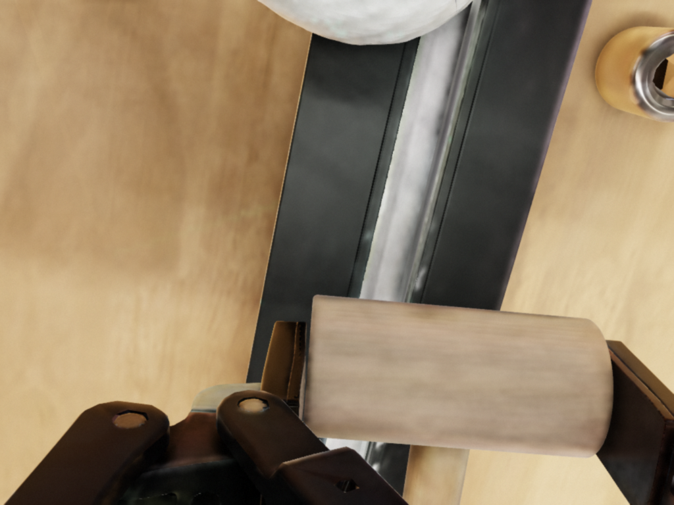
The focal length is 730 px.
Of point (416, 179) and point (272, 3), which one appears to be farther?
point (416, 179)

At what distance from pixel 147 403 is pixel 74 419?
0.095 ft

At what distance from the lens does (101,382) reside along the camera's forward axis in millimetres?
273

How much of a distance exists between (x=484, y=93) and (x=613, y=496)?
0.19m

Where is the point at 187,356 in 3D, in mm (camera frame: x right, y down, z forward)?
(-56, 38, 270)

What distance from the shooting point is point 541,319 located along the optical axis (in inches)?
6.17

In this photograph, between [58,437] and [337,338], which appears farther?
[58,437]

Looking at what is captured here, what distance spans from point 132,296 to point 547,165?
0.505 ft

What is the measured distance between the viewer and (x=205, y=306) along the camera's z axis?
0.867ft

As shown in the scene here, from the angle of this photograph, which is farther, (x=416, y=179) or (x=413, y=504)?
(x=416, y=179)

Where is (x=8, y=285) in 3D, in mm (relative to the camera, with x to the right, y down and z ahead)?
(-117, 12, 260)

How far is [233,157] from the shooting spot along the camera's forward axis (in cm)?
24.7

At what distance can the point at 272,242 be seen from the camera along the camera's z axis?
19.9 cm

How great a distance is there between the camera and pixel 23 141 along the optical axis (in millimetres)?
244

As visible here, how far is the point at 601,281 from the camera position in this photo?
0.870ft

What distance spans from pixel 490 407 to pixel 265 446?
2.25 inches

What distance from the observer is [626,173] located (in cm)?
25.2
